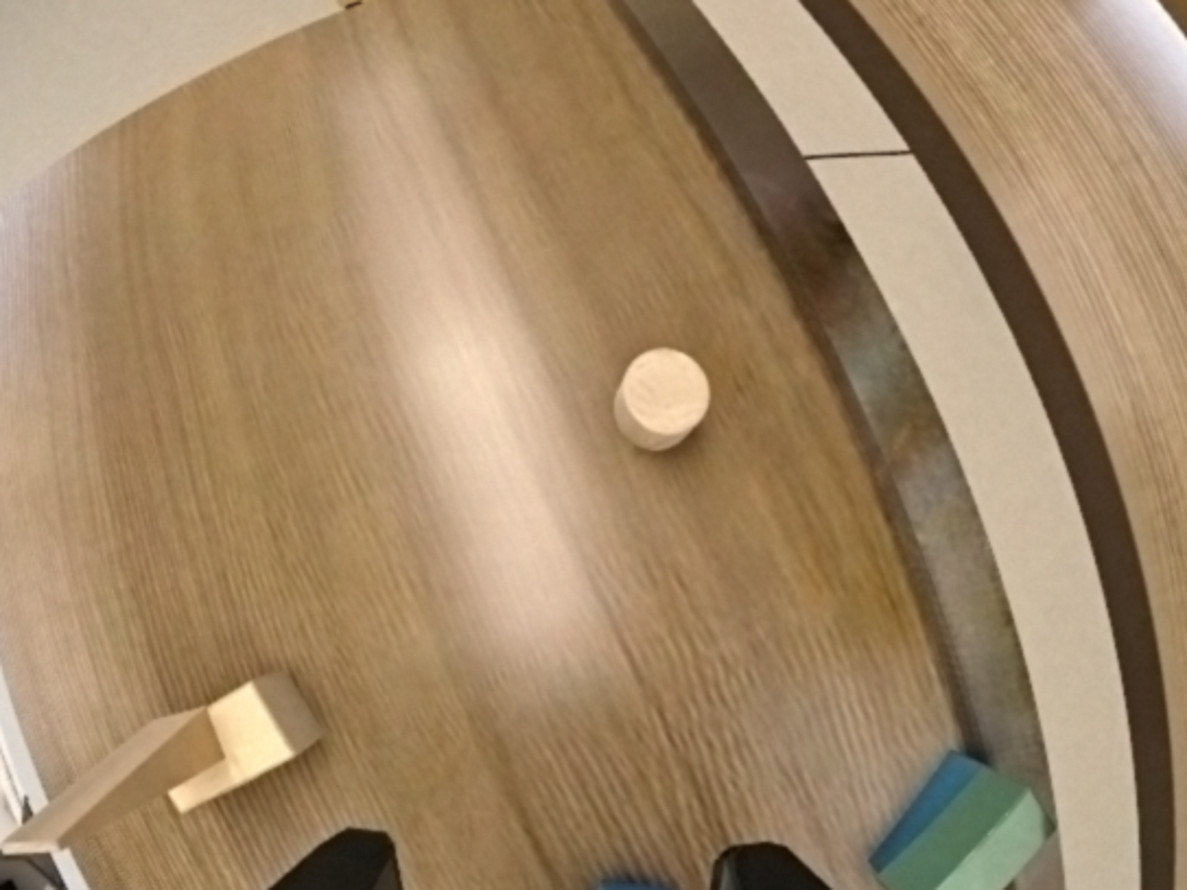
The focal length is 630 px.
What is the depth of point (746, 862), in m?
0.08
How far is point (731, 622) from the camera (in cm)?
22.2
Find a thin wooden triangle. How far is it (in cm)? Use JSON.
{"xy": [103, 792], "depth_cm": 11.9}
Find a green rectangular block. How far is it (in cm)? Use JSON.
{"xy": [965, 867], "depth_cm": 15.0}
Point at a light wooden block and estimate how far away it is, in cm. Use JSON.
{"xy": [248, 724], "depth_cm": 18.4}
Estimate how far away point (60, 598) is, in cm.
21.8
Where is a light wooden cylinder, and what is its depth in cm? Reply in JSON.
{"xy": [645, 392], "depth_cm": 20.4}
